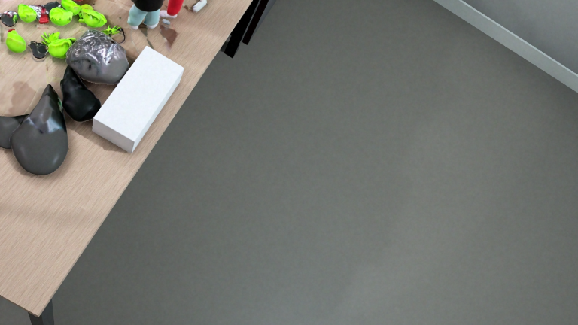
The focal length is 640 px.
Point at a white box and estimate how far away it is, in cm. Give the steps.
Pixel: (142, 86)
Endpoints: (109, 140), (165, 57)
Apparent span = √((165 - 109)² + (140 - 57)²) = 100 px
True span ≈ 23.1 cm
Depth = focal length · true span / apparent span = 640 · 23.1 / 100 = 147.8 cm
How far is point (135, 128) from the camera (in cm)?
137.5
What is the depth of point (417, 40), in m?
2.809
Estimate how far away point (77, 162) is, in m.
1.380
